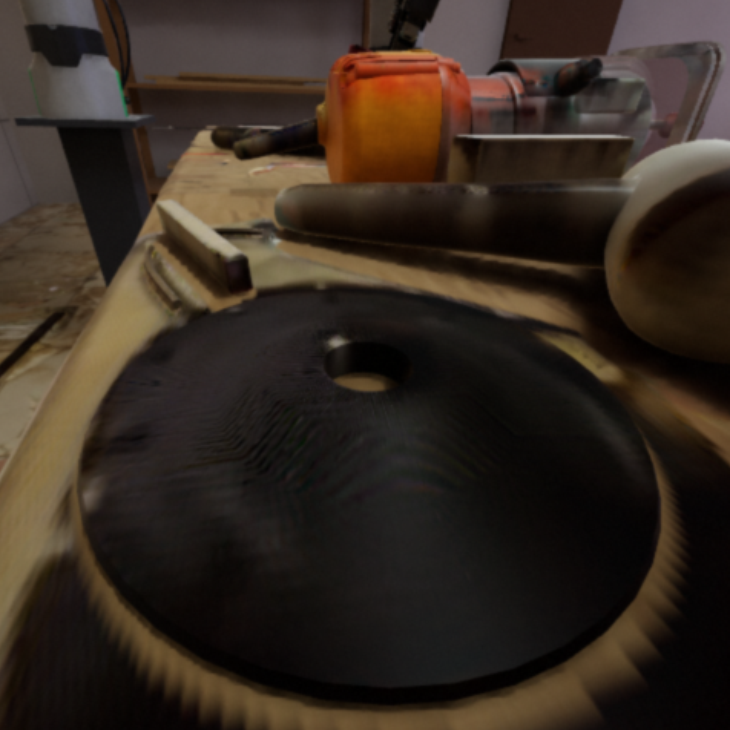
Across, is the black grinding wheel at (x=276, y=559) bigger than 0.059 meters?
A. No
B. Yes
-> B
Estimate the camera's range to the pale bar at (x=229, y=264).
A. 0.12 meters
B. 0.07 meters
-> A
